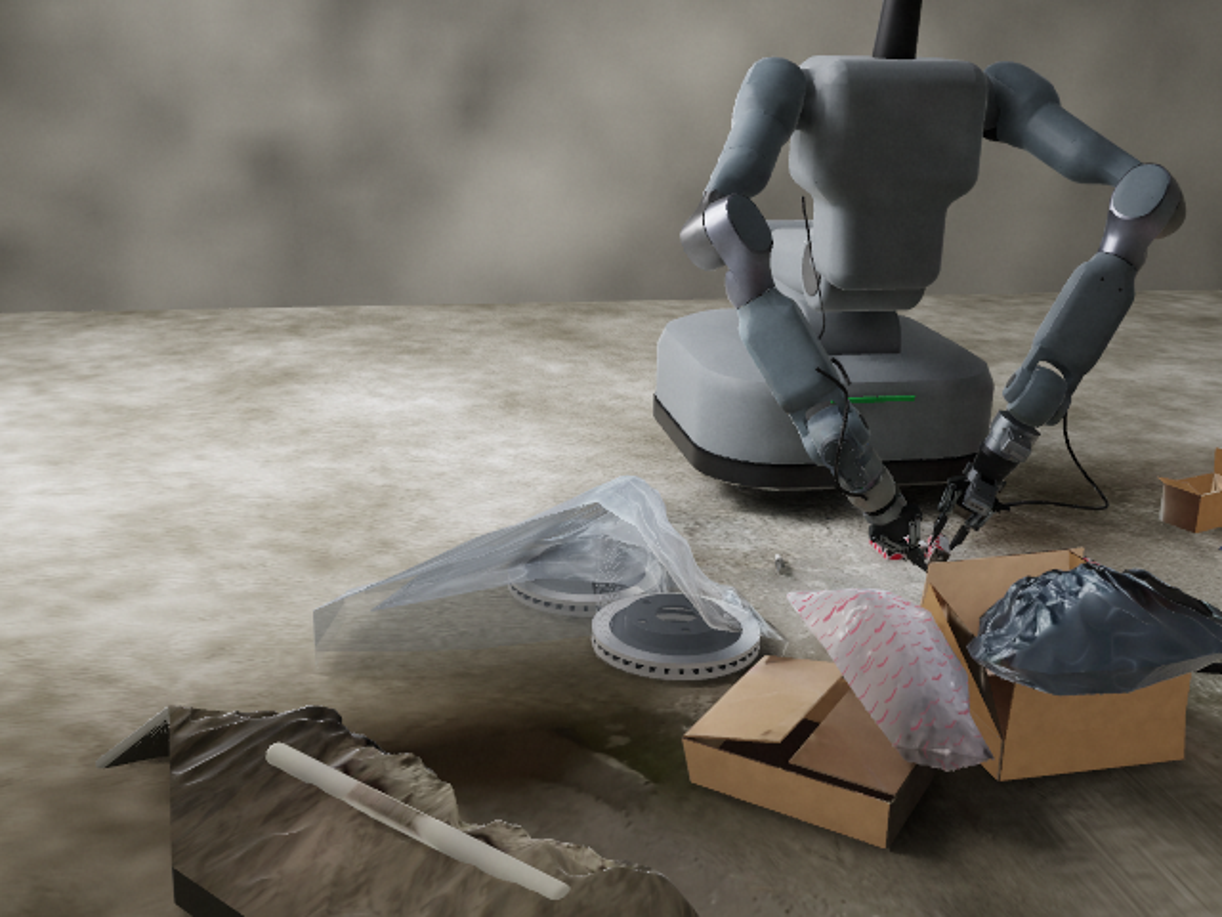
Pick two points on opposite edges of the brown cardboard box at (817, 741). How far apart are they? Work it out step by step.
Real size ≈ 28.0 cm
Endpoints: (712, 705), (931, 781)
Apparent size = sqrt((931 - 712)^2 + (781 - 705)^2) = 232 px
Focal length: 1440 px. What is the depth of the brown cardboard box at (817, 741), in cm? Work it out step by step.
Depth = focal length * real size / apparent size = 1440 * 28.0 / 232 = 173.8 cm
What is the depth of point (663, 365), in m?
2.918
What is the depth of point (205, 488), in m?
2.716
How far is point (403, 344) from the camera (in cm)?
382.5
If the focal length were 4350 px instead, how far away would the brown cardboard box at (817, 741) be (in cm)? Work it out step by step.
Depth = focal length * real size / apparent size = 4350 * 28.0 / 232 = 525.0 cm
